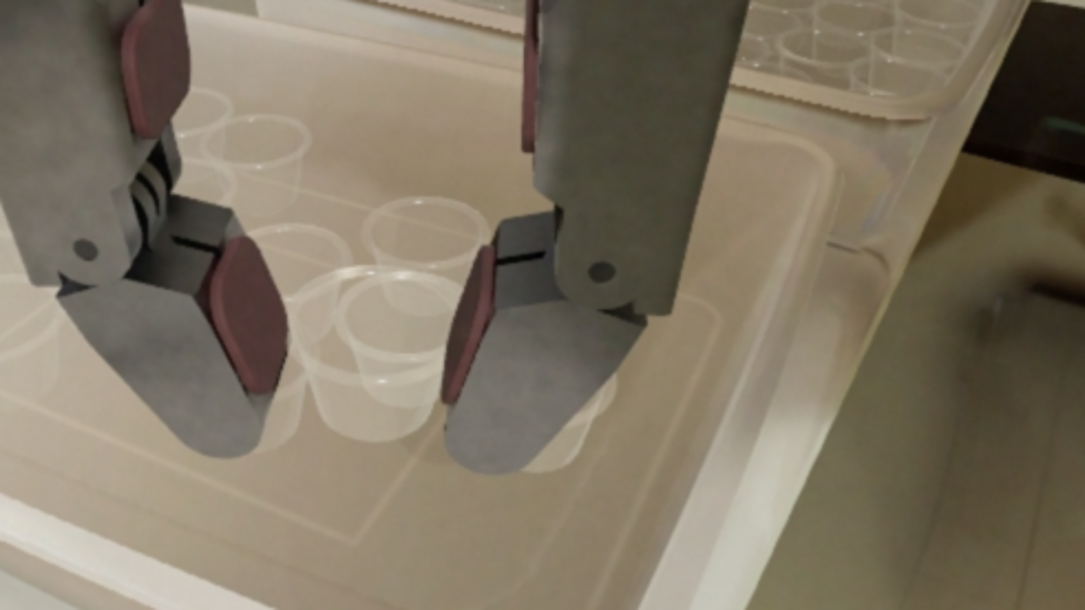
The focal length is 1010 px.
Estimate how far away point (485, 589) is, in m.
0.271
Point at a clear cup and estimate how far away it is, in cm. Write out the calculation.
Position in the image: (359, 343)
Endpoints: (343, 435), (381, 265)
Span in pixels = sqrt((381 - 343)^2 + (435 - 265)^2) = 174 px
Physical span ≈ 4.5 cm
Distance from the camera = focal length * physical span / span in pixels = 1010 * 4.5 / 174 = 26.1 cm
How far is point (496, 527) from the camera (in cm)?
28.7
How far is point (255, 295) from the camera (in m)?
0.224
